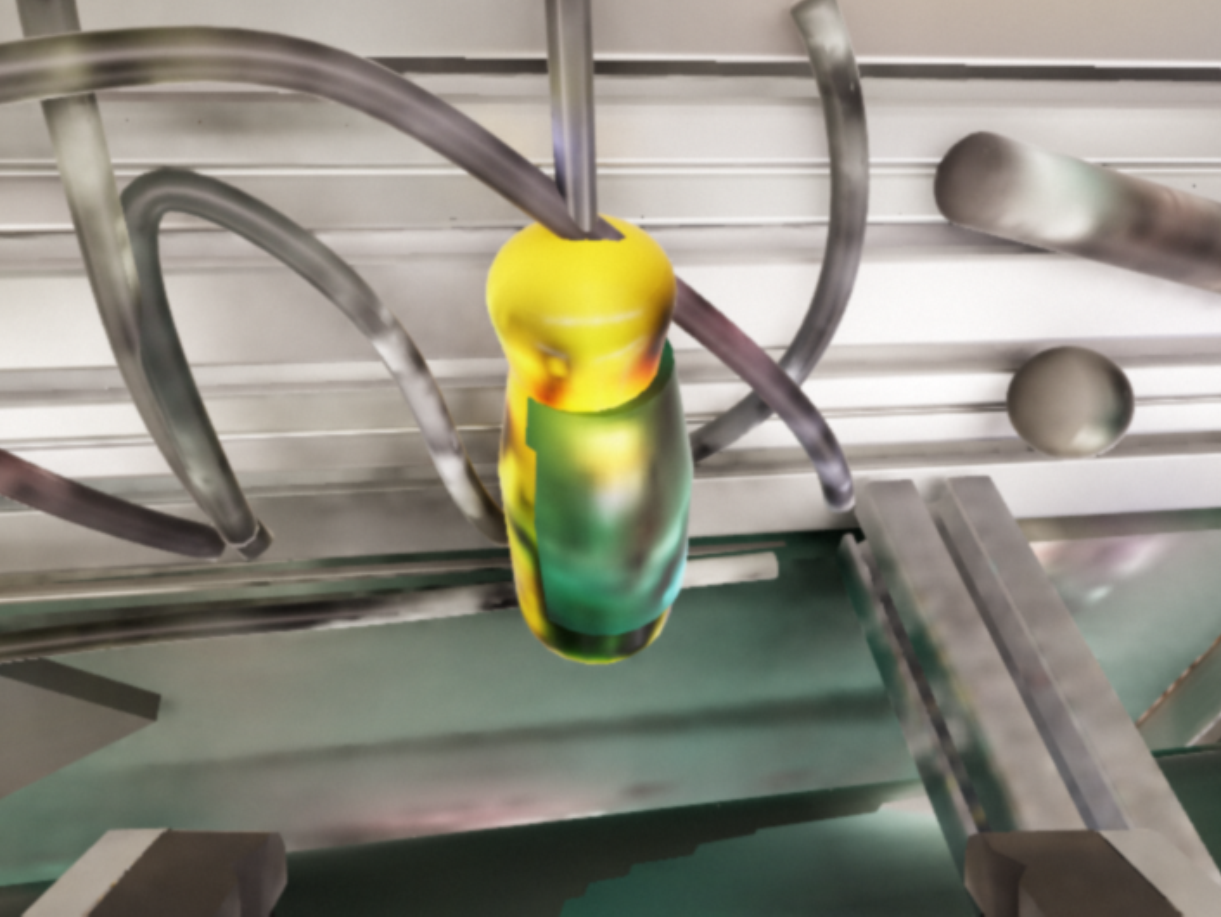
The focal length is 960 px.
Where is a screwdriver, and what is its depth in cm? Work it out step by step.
Location: (611, 405)
Opposite edges: (487, 306), (677, 289)
Apparent size = sqrt((677 - 487)^2 + (306 - 289)^2) = 191 px
True size: about 2.8 cm
Distance = focal length * true size / apparent size = 960 * 2.8 / 191 = 14.1 cm
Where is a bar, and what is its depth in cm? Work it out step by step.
Location: (1168, 246)
Opposite edges: (1132, 271), (1156, 182)
Apparent size = sqrt((1156 - 1132)^2 + (271 - 182)^2) = 92 px
True size: about 1.5 cm
Distance = focal length * true size / apparent size = 960 * 1.5 / 92 = 15.7 cm
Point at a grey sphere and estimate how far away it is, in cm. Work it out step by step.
Location: (1052, 386)
Opposite edges: (1070, 346), (1070, 459)
Apparent size = 459 - 346 = 113 px
True size: about 2.2 cm
Distance = focal length * true size / apparent size = 960 * 2.2 / 113 = 18.7 cm
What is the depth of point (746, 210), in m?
0.16
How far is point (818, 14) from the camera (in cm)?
13.5
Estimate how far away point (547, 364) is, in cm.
14.1
